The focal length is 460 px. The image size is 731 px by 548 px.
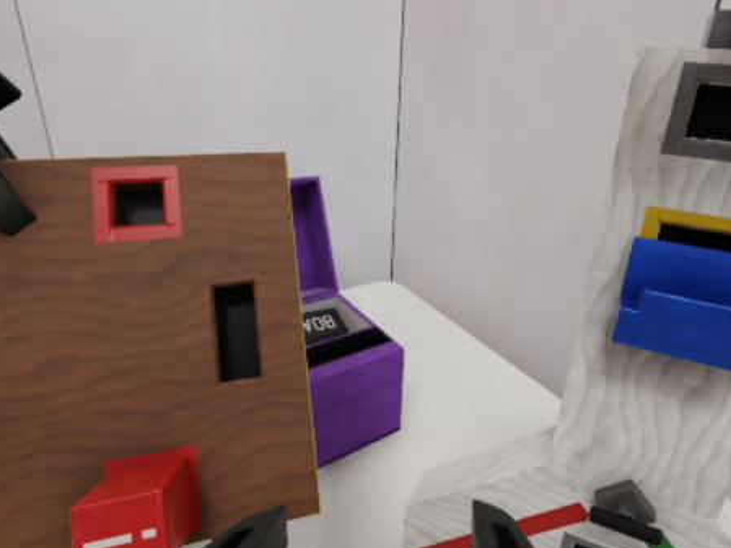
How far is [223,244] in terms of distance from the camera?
0.174m

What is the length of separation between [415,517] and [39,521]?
14.6 cm

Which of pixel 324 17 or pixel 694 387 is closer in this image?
pixel 694 387

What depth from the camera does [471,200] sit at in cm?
55.6

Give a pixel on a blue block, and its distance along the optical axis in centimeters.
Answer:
(692, 313), 11.7 centimeters

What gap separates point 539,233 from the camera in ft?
1.546

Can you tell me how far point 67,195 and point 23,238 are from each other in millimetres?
18

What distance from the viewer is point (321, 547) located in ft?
1.141

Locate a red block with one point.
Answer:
[109, 524]

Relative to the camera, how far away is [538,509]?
0.619 feet

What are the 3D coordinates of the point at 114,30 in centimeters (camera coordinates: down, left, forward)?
(-23.9, 23.6, 48.9)

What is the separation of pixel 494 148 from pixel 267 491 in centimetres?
44.1

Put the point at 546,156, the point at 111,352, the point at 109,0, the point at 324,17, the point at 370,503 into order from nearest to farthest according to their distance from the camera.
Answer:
1. the point at 111,352
2. the point at 370,503
3. the point at 546,156
4. the point at 109,0
5. the point at 324,17

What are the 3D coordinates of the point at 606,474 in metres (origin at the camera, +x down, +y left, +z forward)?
(0.076, -0.093, 0.166)

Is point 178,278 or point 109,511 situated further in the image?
point 178,278

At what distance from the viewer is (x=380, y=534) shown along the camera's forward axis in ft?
1.159

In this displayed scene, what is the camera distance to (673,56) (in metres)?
0.111

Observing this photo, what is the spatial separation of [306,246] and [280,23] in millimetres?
257

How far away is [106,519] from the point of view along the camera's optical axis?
13.4 centimetres
